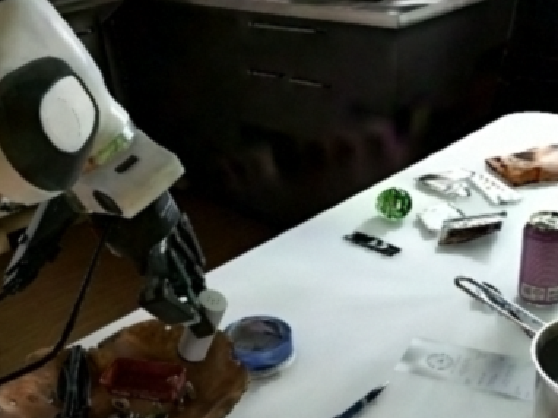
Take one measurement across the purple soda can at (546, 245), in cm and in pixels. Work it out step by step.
Real span ~ 13.0 cm
Edges: (539, 305), (551, 212)
Apparent span = sqrt((551 - 539)**2 + (305 - 212)**2) = 94 px
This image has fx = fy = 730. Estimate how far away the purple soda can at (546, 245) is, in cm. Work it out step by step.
Depth = focal length * real span / apparent span = 730 * 13.0 / 94 = 101.0 cm
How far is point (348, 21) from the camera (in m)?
2.164
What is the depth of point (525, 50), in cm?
212.9
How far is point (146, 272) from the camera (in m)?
0.674
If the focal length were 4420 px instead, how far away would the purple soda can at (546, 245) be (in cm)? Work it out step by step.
Depth = focal length * real span / apparent span = 4420 * 13.0 / 94 = 611.3 cm
